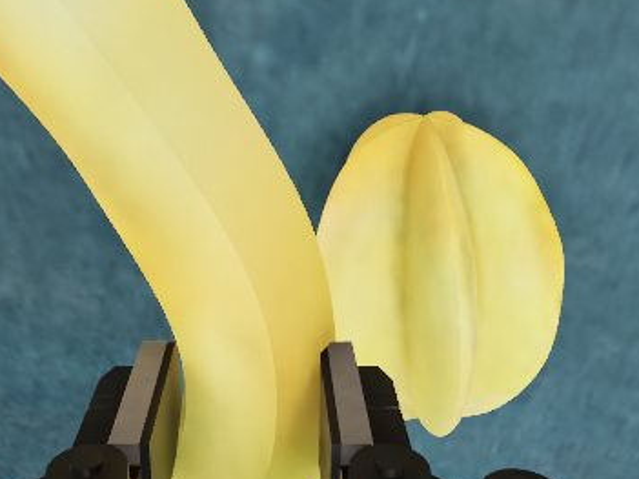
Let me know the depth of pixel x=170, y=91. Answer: approx. 5 inches
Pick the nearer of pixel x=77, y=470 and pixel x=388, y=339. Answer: pixel x=77, y=470
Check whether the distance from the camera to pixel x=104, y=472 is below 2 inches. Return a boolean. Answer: false
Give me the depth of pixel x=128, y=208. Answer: approx. 5 inches
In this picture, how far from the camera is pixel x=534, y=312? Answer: approx. 9 inches
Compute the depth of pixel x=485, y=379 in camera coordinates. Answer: approx. 9 inches
